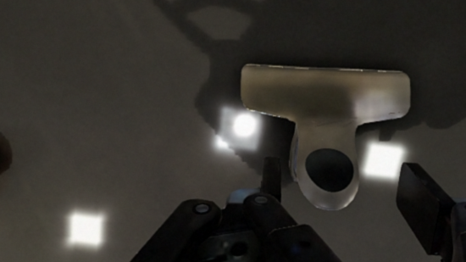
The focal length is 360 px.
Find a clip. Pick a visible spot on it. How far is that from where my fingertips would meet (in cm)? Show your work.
Where the fingertips would meet: pixel (336, 175), depth ≈ 16.7 cm
Clip: pixel (328, 140), depth ≈ 17.8 cm
Ahead = object depth − fingertip depth = 17.8 − 16.7 = 1.1 cm
Right of the fingertips ≈ -0.2 cm
Down from the fingertips ≈ -1.6 cm
Distance = √(ahead² + right² + down²) = √(1.1² + (-0.2)² + (-1.6)²) = 2.0 cm
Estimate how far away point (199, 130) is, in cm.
21.1
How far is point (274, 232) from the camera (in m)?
0.093
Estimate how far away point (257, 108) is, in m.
0.187
